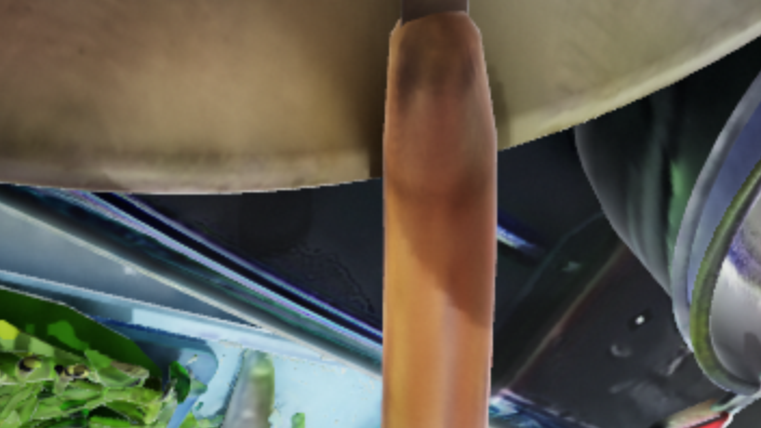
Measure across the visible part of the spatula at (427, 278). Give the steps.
Physical span ~ 1.6 cm
Edges: (384, 278), (494, 279)
Span in pixels = sqrt((494 - 384)**2 + (279 - 278)**2) = 110 px
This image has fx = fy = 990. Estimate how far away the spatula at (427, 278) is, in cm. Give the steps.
Distance from the camera = focal length * physical span / span in pixels = 990 * 1.6 / 110 = 14.4 cm
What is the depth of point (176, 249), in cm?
27.1
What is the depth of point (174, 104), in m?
0.134
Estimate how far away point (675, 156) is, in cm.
23.3
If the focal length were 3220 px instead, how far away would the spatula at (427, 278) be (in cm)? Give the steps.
Distance from the camera = focal length * physical span / span in pixels = 3220 * 1.6 / 110 = 46.8 cm
